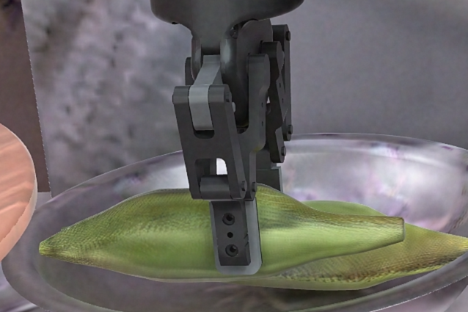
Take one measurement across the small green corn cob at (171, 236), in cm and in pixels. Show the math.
Actual size ≈ 18.5 cm
Opposite edges: (40, 243), (404, 224)
Apparent size = √((404 − 40)² + (243 − 224)²) = 364 px
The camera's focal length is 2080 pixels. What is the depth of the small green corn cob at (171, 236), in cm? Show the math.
Depth = focal length × actual size / apparent size = 2080 × 18.5 / 364 = 105.7 cm
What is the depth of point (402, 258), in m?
1.07
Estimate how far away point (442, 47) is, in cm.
122.5
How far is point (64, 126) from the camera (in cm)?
129.2
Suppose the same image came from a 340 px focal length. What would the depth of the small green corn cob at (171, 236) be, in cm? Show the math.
Depth = focal length × actual size / apparent size = 340 × 18.5 / 364 = 17.3 cm
